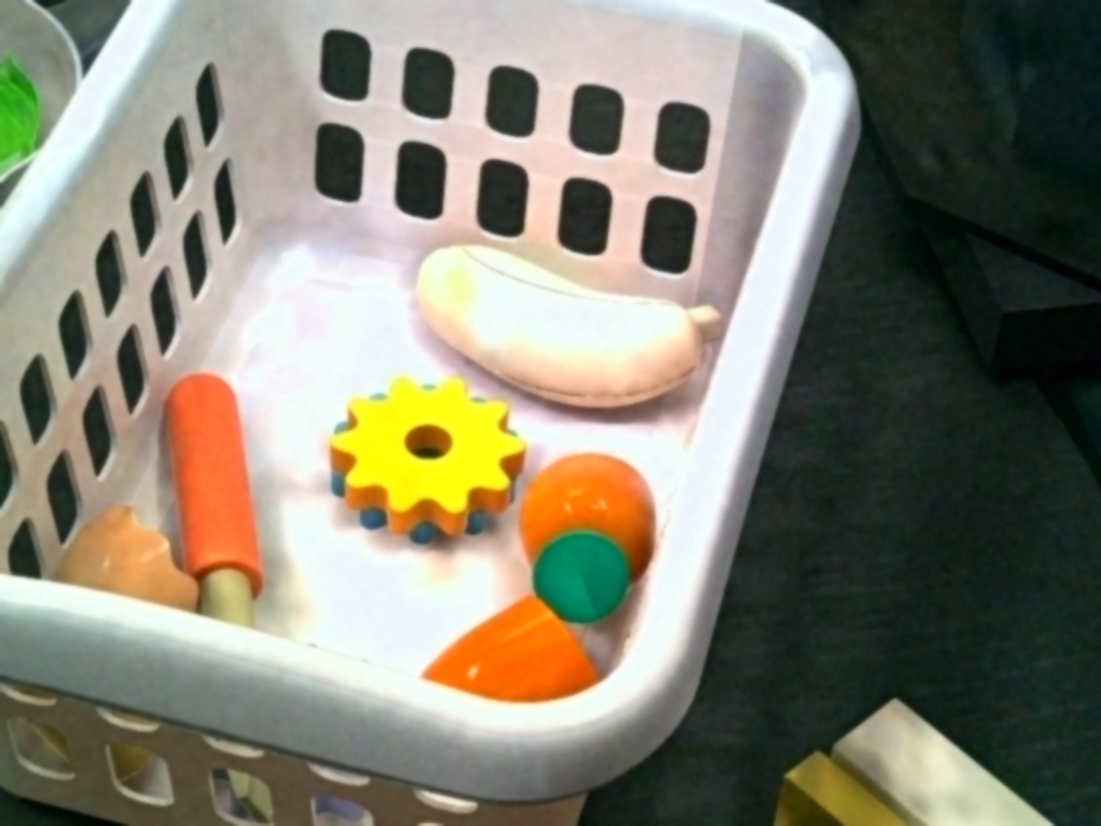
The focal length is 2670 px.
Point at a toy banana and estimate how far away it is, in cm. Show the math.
Pixel: (611, 340)
Endpoints: (417, 296), (695, 369)
Size in the image = √((695 - 417)² + (369 - 296)²) = 287 px
True size ≈ 8.4 cm
Depth = focal length × true size / size in the image = 2670 × 8.4 / 287 = 78.1 cm
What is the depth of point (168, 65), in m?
0.73
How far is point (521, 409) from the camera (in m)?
0.78
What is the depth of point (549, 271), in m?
0.80
